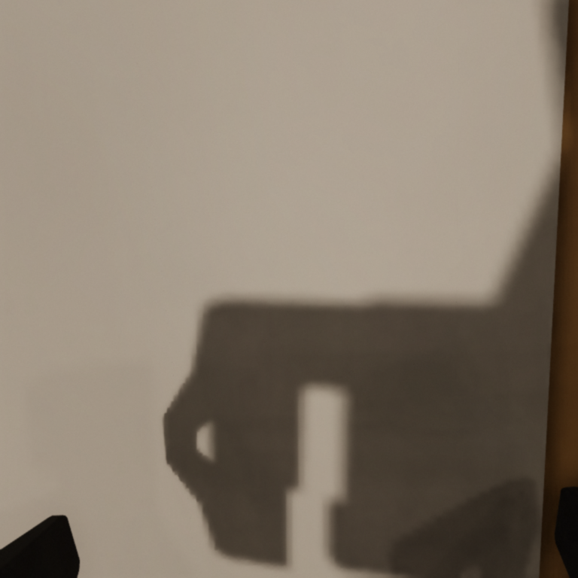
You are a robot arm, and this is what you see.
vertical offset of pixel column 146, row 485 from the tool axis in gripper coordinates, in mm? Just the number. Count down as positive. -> 17
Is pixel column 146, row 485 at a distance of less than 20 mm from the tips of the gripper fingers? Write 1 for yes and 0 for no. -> 0
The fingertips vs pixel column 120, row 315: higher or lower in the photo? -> lower
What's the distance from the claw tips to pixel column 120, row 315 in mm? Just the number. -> 67
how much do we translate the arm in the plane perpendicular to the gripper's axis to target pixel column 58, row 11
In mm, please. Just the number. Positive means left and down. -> [57, -100]
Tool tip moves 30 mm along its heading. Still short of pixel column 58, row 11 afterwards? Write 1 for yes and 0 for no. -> 1
